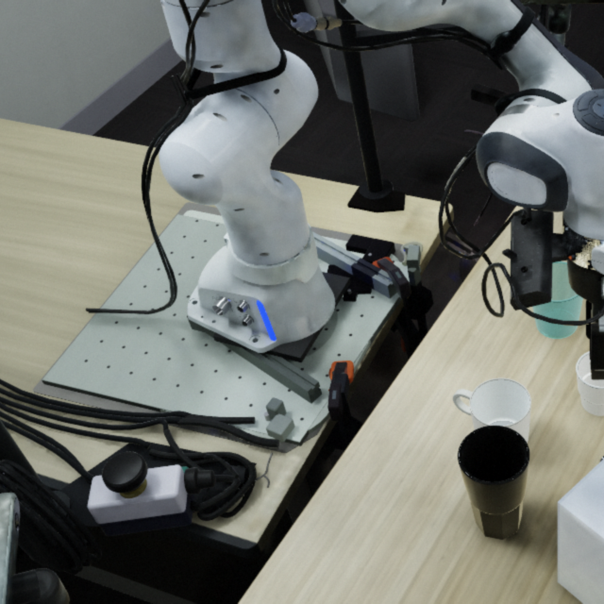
distance from the black cup near (488, 484) to the white cup near (511, 400): 0.7 ft.
the black cup near (488, 484) width across: 0.2 ft.
the black cup near (488, 484) vs the white cup near (511, 400) farther: The white cup.
